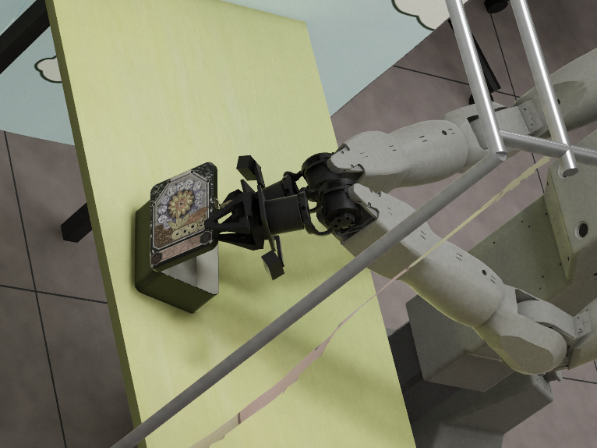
[request] I want to know how far the surface at (539,311) is from the camera.
[reply] 4.57 metres
[request] is the surface at (31,377) nearer to camera compared to the printed metal box at (176,268)
[reply] no
[request] Tell me if the pinkish-beige strip at (262,402) is beyond 7 metres from the camera.
[reply] no
[request] Which is nearer to the camera, would you say: the surface at (558,387) or the surface at (452,410)?
[reply] the surface at (452,410)
[request] What's the 3D distance the pinkish-beige strip at (262,402) to the printed metal box at (176,268)?
[reply] 0.50 metres
